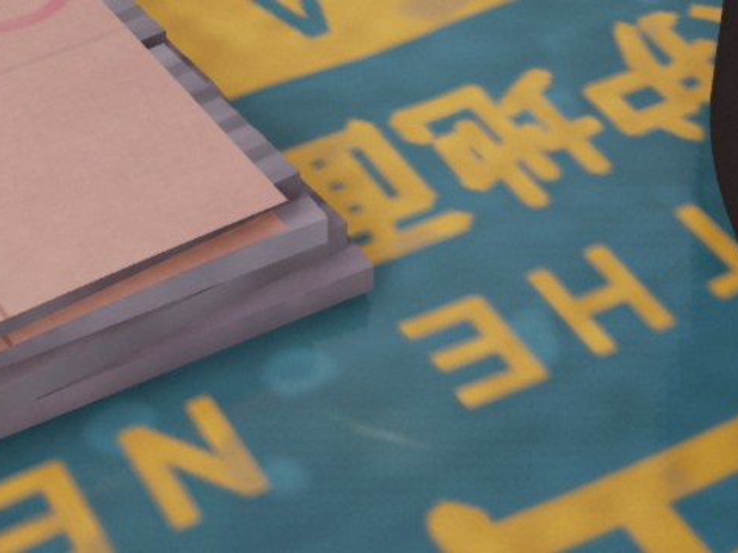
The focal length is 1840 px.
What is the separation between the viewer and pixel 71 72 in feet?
1.16

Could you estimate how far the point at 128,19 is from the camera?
14.42 inches

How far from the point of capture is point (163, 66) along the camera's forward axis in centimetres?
35.5

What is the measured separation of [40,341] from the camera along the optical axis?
31.7cm

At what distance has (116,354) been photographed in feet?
1.07

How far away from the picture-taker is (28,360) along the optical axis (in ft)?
1.04

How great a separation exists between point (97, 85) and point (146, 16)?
0.078 ft

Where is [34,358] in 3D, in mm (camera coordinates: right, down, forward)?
(-58, 14, 318)

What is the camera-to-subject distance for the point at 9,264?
12.42 inches

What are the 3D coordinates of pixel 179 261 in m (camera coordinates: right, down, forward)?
(-0.034, -0.003, 0.327)

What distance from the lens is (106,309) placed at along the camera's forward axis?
0.32 meters

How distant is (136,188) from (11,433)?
0.05 meters

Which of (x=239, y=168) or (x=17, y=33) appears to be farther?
(x=17, y=33)

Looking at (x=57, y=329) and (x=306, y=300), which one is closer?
(x=57, y=329)

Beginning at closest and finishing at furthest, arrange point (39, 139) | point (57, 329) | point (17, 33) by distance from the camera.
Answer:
point (57, 329)
point (39, 139)
point (17, 33)

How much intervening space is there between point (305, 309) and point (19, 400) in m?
0.06

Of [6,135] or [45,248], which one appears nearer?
[45,248]

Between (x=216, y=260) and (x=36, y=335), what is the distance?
3.5cm

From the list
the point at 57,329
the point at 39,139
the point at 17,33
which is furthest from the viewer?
the point at 17,33

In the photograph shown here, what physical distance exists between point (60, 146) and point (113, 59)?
2.7cm

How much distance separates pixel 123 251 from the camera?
0.32 metres

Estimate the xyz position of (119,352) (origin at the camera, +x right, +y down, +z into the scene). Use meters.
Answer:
(-0.044, 0.014, 0.327)

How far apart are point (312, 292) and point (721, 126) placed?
0.09m
